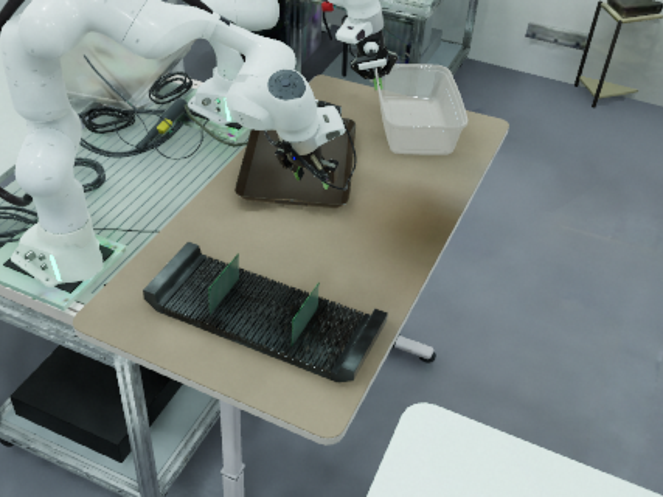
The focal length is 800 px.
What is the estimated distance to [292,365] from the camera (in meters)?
1.588

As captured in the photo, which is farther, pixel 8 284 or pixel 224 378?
pixel 8 284

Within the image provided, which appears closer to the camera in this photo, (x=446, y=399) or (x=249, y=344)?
(x=249, y=344)

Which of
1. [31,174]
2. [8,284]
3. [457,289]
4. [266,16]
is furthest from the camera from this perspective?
[457,289]

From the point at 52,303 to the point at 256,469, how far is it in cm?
94.7

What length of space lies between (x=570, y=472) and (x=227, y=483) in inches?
35.20

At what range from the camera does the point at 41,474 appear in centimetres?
242.5

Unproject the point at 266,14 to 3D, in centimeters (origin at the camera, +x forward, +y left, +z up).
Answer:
(227.6, 18.6, 66.6)

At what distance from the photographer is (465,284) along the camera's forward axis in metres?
3.172

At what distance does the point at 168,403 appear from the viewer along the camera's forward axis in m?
2.471

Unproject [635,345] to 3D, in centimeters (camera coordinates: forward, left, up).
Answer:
(297.8, -111.9, -35.7)

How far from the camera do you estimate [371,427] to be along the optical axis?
263.0cm

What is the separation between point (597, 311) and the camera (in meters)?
3.102

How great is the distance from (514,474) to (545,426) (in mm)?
1334

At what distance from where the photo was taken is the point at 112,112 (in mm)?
2497

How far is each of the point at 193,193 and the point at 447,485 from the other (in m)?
1.154

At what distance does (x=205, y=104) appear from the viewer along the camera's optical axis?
8.098 feet
